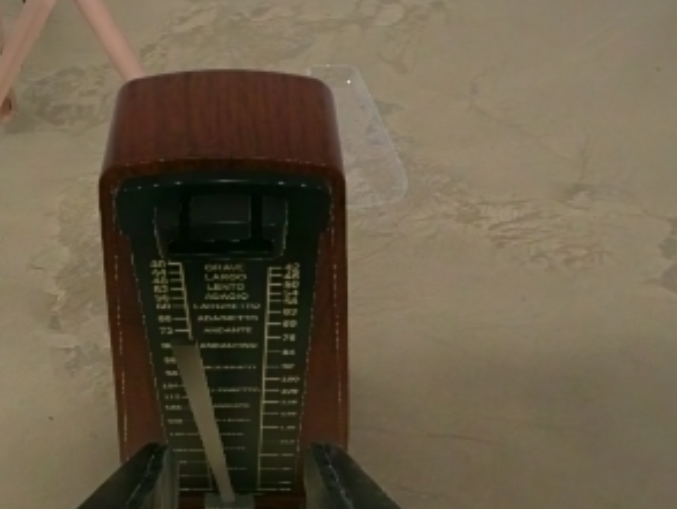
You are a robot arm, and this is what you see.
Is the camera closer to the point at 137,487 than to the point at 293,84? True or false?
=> true
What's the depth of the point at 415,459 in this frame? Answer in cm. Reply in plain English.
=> Roughly 24.9 cm from the viewpoint.
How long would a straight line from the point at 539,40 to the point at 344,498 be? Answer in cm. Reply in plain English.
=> The distance is about 52.7 cm.
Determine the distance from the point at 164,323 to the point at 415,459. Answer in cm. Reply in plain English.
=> Best guess: 19.5 cm.
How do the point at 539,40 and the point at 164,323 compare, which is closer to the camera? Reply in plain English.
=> It looks like the point at 164,323 is nearer.
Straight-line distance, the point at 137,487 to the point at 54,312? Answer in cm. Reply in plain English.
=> My estimate is 24.6 cm.
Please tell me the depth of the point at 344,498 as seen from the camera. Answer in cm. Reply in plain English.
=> Depth: 6.4 cm.
